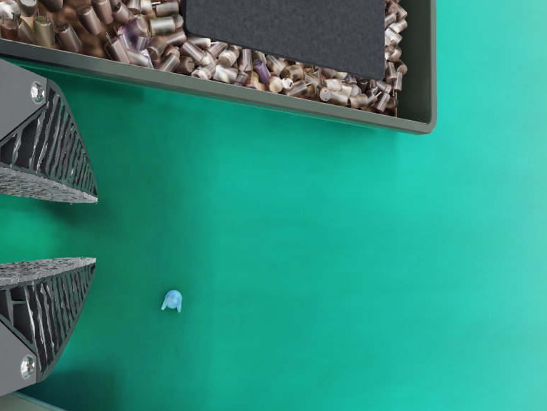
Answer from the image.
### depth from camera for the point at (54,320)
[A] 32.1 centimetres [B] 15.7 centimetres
B

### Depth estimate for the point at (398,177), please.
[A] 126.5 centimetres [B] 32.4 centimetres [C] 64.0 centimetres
B

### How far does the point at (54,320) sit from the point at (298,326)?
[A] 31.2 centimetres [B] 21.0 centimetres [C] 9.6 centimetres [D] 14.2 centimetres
D

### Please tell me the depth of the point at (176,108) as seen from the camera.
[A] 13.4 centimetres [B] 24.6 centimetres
B

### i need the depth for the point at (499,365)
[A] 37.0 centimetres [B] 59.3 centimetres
A

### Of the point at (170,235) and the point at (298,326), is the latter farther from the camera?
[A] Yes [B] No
A

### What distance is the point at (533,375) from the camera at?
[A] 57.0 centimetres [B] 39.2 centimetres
B

